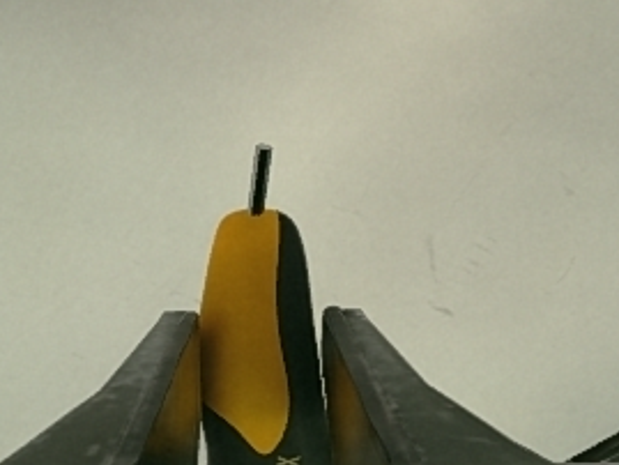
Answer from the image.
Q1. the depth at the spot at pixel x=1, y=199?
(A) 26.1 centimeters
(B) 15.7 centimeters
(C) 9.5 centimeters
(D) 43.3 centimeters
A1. A

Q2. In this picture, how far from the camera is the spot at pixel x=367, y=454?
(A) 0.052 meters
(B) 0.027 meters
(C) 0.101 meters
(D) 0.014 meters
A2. C

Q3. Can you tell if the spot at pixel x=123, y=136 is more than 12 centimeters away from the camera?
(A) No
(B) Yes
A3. B

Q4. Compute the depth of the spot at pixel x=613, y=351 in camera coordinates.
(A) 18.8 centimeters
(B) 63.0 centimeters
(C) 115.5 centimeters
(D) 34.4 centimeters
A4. D

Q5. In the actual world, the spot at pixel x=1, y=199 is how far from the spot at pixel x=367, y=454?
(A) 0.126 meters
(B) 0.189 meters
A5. B

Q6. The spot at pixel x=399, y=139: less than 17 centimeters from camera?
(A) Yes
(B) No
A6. B

